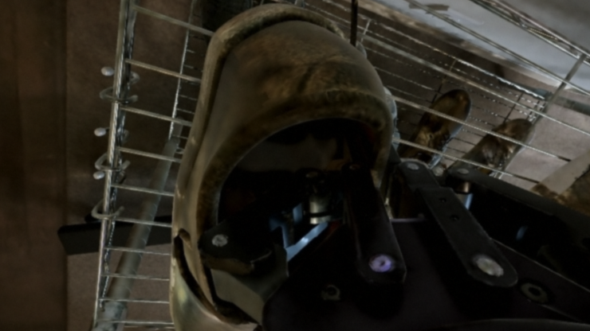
I want to know how far the metal hook at (98, 165) is from the wire shoe rack at (111, 325). Measure in centimeters. No need to be exact. Answer in JSON.
Answer:
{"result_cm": 18}
How much farther than point (505, 330) is the wire shoe rack at (111, 325) from the camera? Measure in centimeters. No need to be exact. Answer in JSON.
Answer:
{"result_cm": 25}
Say which is nearer to the lens: point (548, 94) or the metal hook at (98, 165). Answer in JSON.
Answer:
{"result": "metal hook at (98, 165)"}
Looking at this photo, what's the depth of point (408, 143)? Measure in centimeters. No need to be exact. Answer in JSON.
Answer:
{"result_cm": 25}
